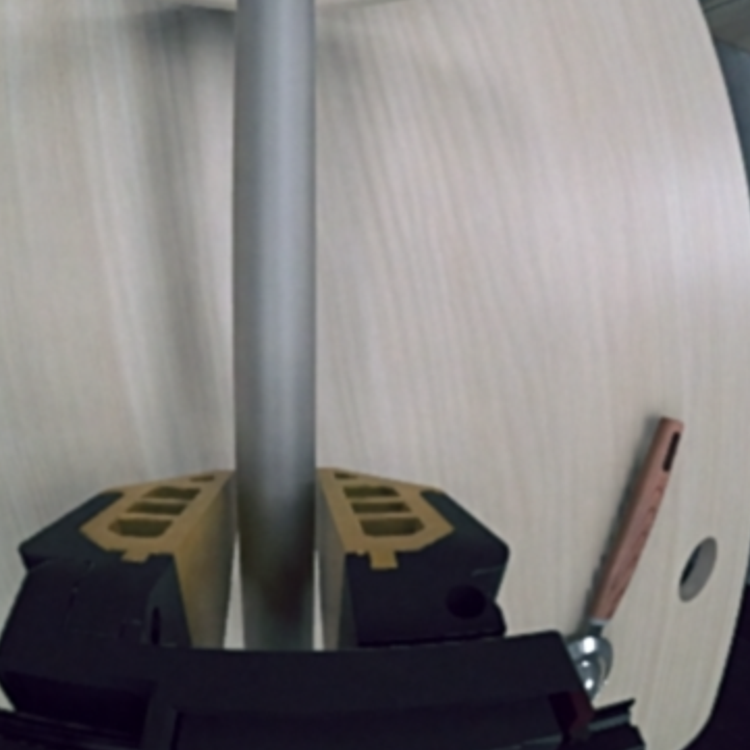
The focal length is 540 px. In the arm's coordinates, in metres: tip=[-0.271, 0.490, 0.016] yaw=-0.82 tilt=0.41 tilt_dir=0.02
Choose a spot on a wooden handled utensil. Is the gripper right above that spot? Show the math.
Wooden handled utensil: at (626, 539)
Spot straight below the gripper: (238, 440)
Gap right in the picture ≈ 0.203 m
Gap up in the picture ≈ -0.072 m
Picture right, in the arm's axes = (cos(yaw), sin(yaw)) = (cos(-0.82), sin(-0.82)) = (0.682, -0.731)
Picture up, in the arm's axes = (-sin(yaw), cos(yaw)) = (0.731, 0.682)
Move = gap right × picture right + gap up × picture up = 0.203 × (0.682, -0.731) + (-0.072) × (0.731, 0.682) = (0.086, -0.197) m
Goal = tip + move = (-0.271, 0.490) + (0.086, -0.197) = (-0.185, 0.293) m
Length of the move = √(0.086² + (-0.197)²) = 0.215 m
Lined up (within 0.02 m)? 0.215 ≥ 0.02, so no
